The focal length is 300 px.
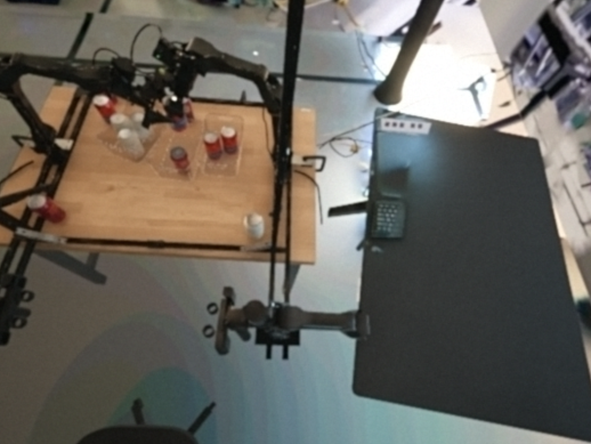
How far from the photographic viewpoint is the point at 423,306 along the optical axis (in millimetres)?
1062

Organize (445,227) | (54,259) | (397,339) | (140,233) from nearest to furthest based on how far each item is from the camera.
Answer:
(397,339) < (140,233) < (445,227) < (54,259)

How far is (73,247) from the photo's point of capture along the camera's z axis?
105.5 centimetres

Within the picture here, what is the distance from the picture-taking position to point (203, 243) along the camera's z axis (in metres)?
1.09

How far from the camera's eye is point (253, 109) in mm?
1431

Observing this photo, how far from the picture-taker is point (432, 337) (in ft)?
3.34

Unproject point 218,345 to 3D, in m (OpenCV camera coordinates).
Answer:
(-0.200, 0.318, 0.755)

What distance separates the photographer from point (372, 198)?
48.87 inches

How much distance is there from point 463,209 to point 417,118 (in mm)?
504

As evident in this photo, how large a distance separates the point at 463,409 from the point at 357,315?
0.45m

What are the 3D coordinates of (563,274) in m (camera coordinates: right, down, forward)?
(1.029, 0.204, 1.175)

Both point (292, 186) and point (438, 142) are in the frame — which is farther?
point (438, 142)

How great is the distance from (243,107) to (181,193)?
52.8cm

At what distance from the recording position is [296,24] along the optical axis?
15.21 inches

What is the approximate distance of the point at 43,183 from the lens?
3.759 feet

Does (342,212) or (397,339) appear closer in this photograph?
(397,339)

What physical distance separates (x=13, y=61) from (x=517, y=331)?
1.79 meters
